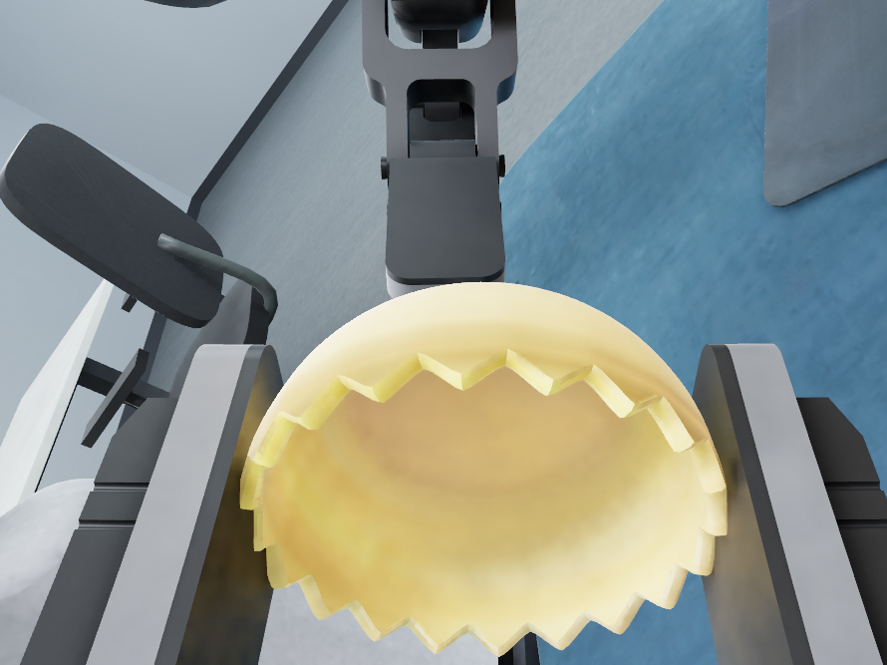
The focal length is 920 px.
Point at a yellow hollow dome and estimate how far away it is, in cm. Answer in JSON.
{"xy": [423, 496], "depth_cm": 10.9}
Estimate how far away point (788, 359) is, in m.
0.436
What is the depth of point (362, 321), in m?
0.083
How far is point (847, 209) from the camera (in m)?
0.450
